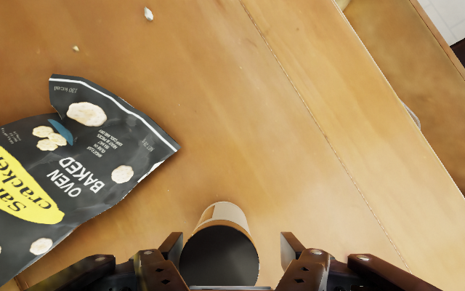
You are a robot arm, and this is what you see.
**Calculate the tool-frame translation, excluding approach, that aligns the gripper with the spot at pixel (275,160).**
4.1 cm right / 5.7 cm up

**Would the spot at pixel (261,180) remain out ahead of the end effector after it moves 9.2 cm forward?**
nope

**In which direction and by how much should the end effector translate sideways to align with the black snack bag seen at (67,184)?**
12.4 cm left

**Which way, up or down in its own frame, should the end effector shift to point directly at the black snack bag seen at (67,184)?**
up

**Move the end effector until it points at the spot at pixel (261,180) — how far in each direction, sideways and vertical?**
2.8 cm right / 3.8 cm up

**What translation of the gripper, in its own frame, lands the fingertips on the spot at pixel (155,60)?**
7.5 cm left / 15.5 cm up / 6.2 cm forward

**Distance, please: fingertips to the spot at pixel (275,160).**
9.5 cm

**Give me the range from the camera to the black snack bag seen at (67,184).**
17.7 cm

